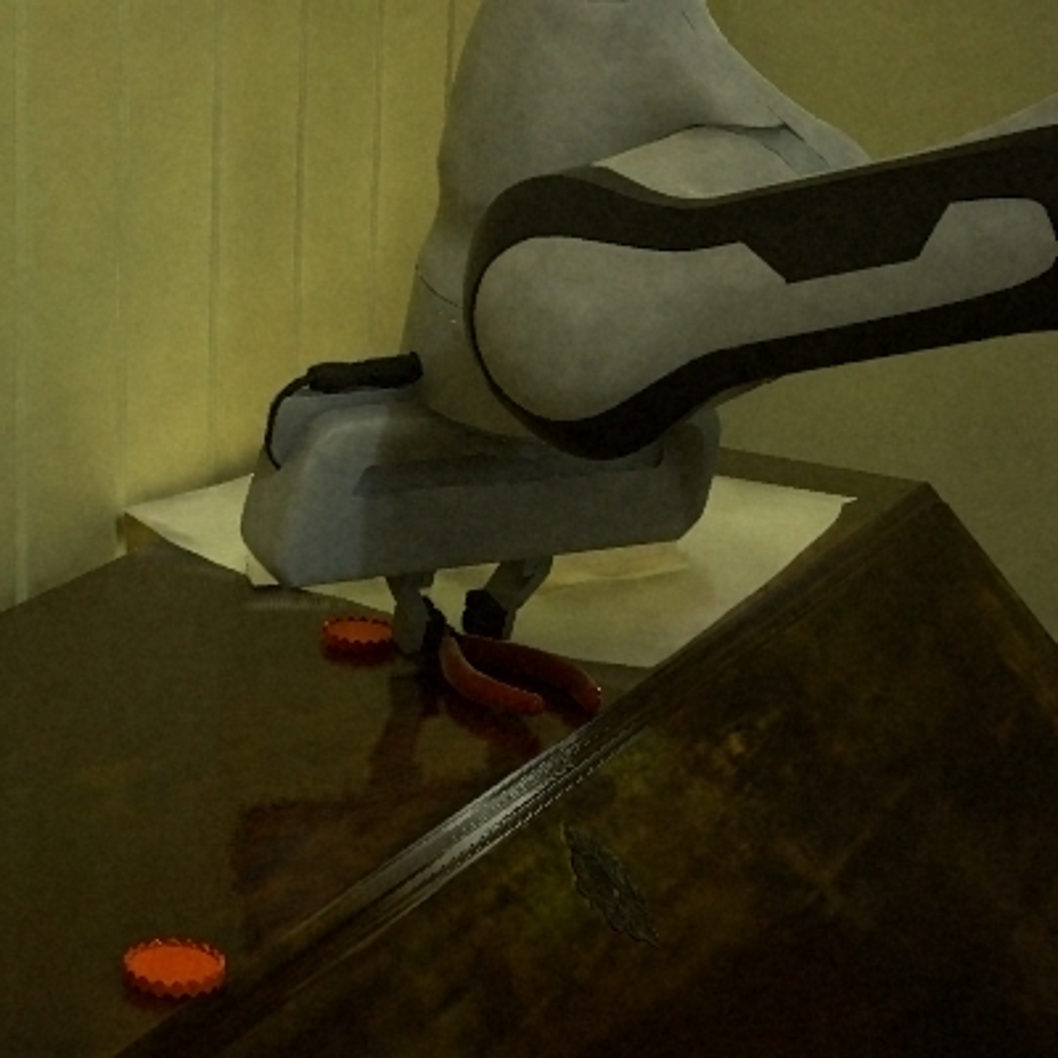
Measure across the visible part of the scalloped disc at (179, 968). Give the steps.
True size ≈ 3.2 cm
Edges: (124, 968), (224, 968)
Size in pixels = 224 - 124 = 100 px
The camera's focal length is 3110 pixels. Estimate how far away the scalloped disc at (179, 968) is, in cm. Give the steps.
Distance = focal length * true size / size in pixels = 3110 * 3.2 / 100 = 99.5 cm
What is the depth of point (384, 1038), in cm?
100.4
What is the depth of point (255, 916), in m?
1.036
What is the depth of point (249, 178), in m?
1.513
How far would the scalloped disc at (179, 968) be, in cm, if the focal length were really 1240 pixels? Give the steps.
Distance = focal length * true size / size in pixels = 1240 * 3.2 / 100 = 39.7 cm
